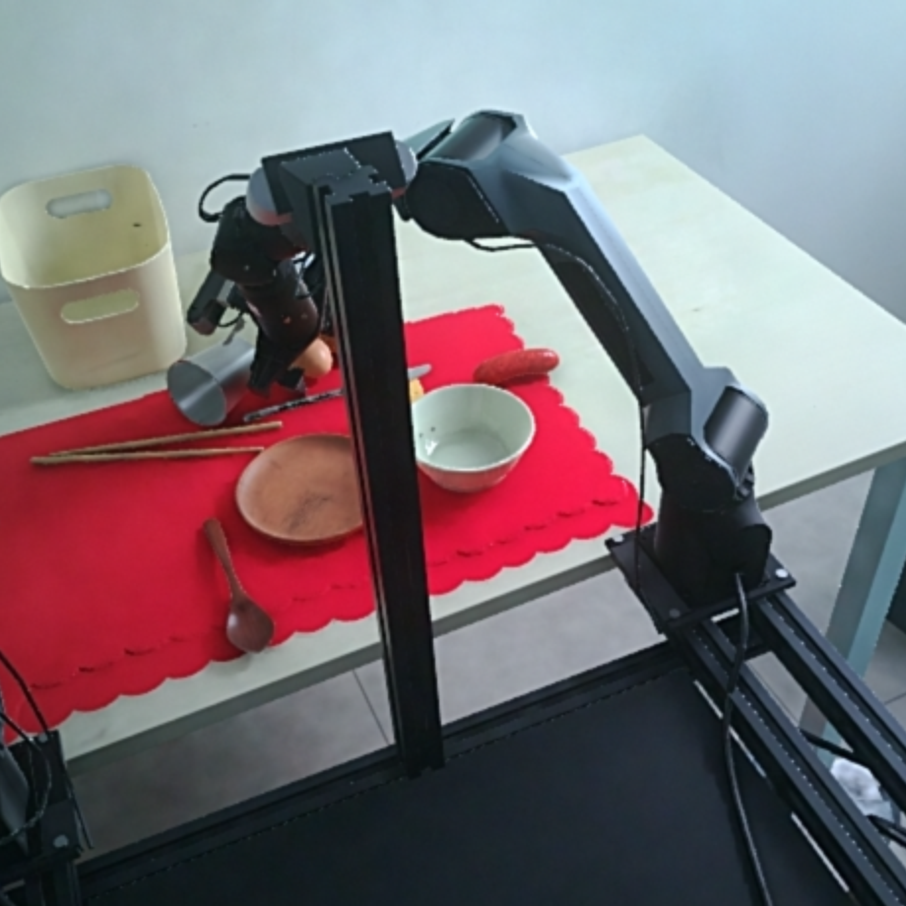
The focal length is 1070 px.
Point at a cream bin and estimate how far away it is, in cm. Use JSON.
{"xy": [119, 298], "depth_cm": 131.9}
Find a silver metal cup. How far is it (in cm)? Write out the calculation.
Pixel: (207, 392)
Edge pixels: (202, 350), (230, 411)
Apparent span = √((230 - 202)² + (411 - 350)²) = 67 px
True span ≈ 7.0 cm
Distance = focal length · true span / apparent span = 1070 · 7.0 / 67 = 111.8 cm
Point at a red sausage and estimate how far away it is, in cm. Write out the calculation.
Pixel: (532, 363)
Edge pixels: (472, 374), (559, 355)
Apparent span = √((559 - 472)² + (374 - 355)²) = 89 px
True span ≈ 9.6 cm
Distance = focal length · true span / apparent span = 1070 · 9.6 / 89 = 115.4 cm
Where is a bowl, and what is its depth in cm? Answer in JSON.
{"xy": [501, 428], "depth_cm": 107.1}
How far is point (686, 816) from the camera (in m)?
0.787
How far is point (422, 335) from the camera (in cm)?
122.4
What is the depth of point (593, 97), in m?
1.504
